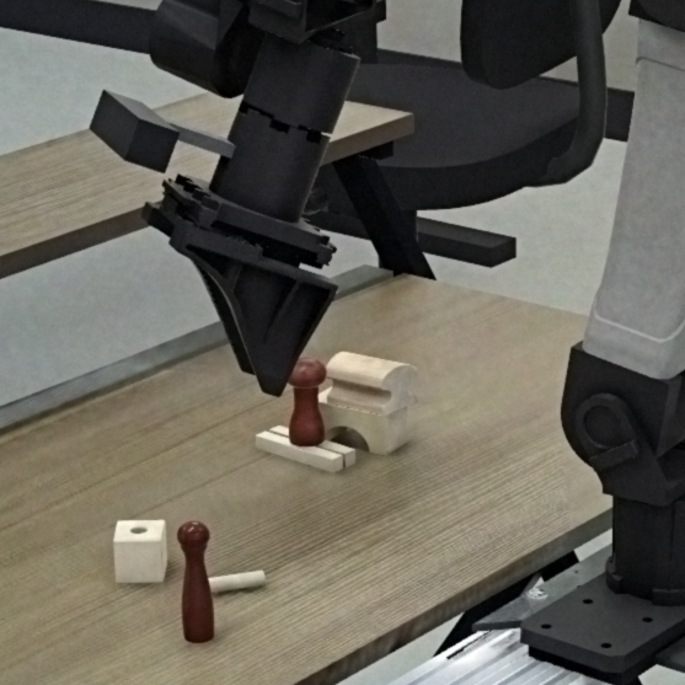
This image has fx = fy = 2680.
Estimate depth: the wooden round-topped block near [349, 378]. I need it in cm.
177 centimeters.

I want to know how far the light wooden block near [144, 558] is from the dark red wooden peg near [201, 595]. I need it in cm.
9 centimeters.

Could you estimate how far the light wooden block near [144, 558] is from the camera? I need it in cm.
159 centimeters.

